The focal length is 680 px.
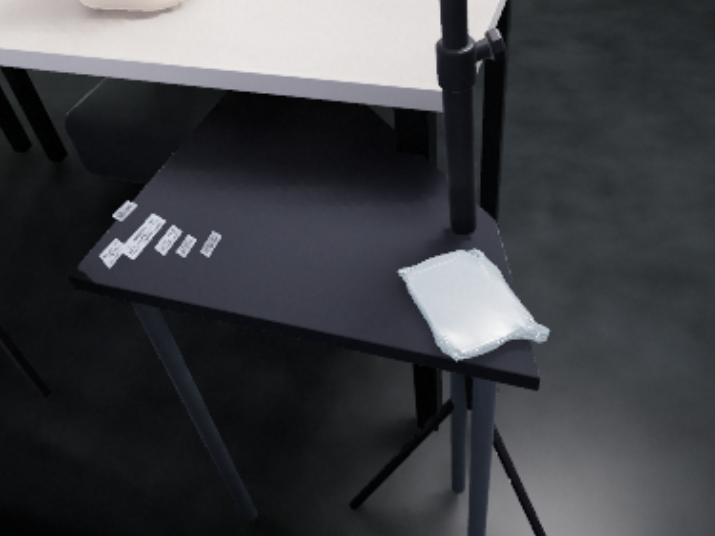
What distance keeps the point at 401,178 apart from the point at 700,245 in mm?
1020

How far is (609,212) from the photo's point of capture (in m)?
1.596

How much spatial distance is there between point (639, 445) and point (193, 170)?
0.894 m

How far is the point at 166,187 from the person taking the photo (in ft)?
2.628

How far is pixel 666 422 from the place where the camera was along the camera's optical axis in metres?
1.209

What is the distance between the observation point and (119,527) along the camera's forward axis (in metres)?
1.182

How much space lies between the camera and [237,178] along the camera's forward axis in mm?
800

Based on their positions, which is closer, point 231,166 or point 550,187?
point 231,166

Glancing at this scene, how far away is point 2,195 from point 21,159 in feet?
0.543

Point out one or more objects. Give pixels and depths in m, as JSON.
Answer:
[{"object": "plastic wrapper", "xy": [462, 290], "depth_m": 0.622}]

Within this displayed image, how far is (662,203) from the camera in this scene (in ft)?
5.250

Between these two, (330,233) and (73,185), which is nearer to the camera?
(330,233)

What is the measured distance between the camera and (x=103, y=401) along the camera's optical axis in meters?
1.370

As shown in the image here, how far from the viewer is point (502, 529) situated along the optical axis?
1109 millimetres

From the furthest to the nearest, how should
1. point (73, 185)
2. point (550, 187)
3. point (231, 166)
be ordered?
point (73, 185)
point (550, 187)
point (231, 166)

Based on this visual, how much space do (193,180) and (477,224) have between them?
0.341m

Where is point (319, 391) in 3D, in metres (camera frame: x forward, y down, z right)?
(1.332, 0.243, -0.075)

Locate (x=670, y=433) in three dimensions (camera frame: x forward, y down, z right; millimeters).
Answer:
(1193, 294, 555)
